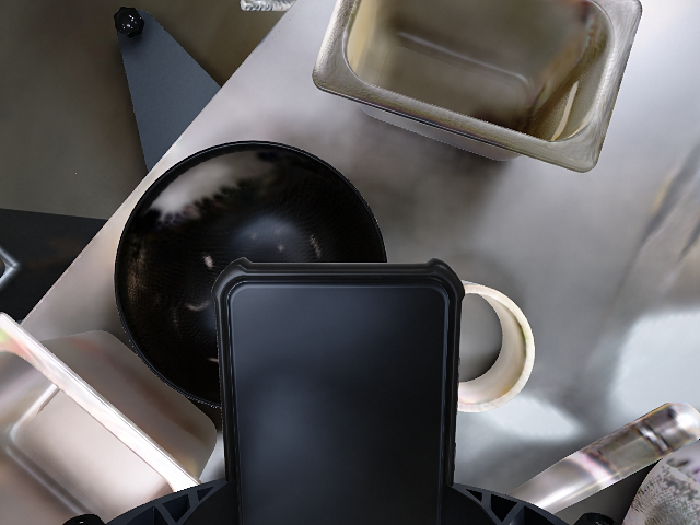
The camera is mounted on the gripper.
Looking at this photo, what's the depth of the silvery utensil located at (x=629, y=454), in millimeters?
approximately 298 millimetres

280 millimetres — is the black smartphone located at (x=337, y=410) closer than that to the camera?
yes

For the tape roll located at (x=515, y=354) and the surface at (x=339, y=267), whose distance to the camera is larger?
the tape roll located at (x=515, y=354)

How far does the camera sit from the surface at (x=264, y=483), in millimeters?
approximately 160 millimetres

